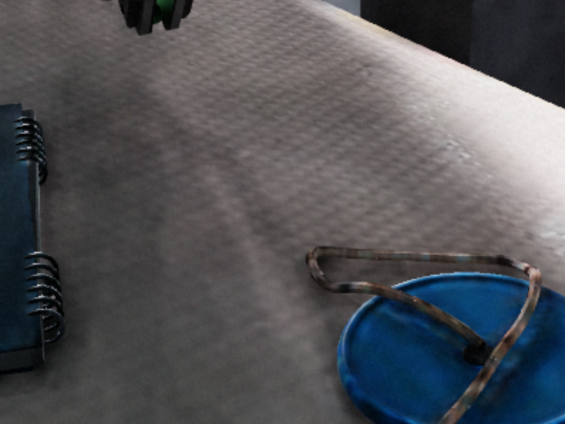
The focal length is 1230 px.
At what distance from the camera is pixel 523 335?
0.472 m

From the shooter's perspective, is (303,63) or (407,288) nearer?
(407,288)

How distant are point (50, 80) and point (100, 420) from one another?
0.979ft

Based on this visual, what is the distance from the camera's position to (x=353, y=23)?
76.6 cm

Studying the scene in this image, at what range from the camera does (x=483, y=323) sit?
1.572 feet

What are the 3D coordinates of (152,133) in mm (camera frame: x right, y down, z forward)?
(-67, -41, 644)

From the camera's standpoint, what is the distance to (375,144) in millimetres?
628

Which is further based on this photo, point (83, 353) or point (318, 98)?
point (318, 98)

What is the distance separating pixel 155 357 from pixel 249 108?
21.7cm

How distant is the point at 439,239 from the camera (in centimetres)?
54.9

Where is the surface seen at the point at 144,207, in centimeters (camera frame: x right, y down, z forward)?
(-6.4, -0.2, 58.1)

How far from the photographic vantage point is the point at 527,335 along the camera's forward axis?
47.2cm

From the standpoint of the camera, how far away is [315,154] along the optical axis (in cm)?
62.0

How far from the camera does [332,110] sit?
66.2 cm

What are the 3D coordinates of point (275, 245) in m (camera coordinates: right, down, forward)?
(-0.003, 0.015, 0.549)

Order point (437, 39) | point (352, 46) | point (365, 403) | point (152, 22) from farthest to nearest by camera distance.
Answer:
point (437, 39) → point (352, 46) → point (152, 22) → point (365, 403)

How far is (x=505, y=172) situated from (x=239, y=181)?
0.427 ft

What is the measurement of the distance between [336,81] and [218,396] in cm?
27.6

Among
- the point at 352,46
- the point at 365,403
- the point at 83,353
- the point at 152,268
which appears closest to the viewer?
the point at 365,403

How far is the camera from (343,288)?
501mm

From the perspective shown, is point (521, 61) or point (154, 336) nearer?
point (154, 336)

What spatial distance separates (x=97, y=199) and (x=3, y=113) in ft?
0.269

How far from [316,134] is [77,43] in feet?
0.606
